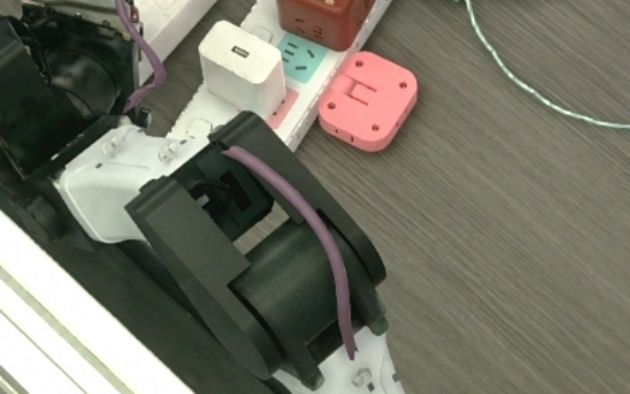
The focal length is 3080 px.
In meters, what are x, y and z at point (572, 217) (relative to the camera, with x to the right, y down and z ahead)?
(0.181, 0.014, 2.160)

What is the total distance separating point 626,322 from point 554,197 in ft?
0.354

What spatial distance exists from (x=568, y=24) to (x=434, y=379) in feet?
0.968

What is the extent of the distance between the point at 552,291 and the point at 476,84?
172mm

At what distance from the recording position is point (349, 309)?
5.628 ft

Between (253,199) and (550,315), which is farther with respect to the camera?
(550,315)

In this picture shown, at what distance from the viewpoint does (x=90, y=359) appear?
105.3 centimetres

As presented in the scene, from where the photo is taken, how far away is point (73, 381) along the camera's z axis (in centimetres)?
103.9

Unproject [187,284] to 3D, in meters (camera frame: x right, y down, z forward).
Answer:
(-0.072, 0.049, 1.742)

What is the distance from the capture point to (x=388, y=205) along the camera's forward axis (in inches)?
85.48

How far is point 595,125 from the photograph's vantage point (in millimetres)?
2192

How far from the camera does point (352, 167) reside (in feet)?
7.171

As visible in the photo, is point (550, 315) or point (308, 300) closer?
point (308, 300)

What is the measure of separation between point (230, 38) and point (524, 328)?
28.6 cm

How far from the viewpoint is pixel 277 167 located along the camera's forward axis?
174.0 centimetres

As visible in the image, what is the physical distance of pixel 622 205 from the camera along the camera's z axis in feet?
7.095

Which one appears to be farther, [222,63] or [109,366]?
[222,63]
